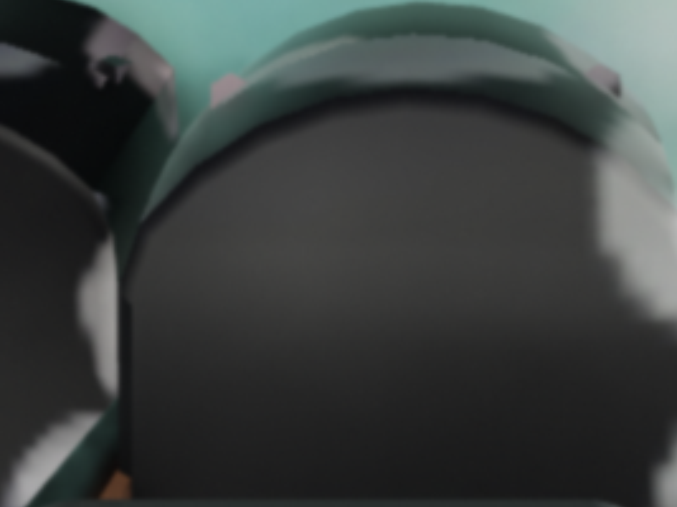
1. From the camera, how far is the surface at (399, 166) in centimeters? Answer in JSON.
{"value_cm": 10.1}
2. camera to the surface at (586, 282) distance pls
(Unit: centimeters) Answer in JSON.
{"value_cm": 9.8}
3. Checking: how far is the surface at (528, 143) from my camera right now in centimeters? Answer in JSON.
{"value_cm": 9.8}
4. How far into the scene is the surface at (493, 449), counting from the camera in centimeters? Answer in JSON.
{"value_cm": 10.1}
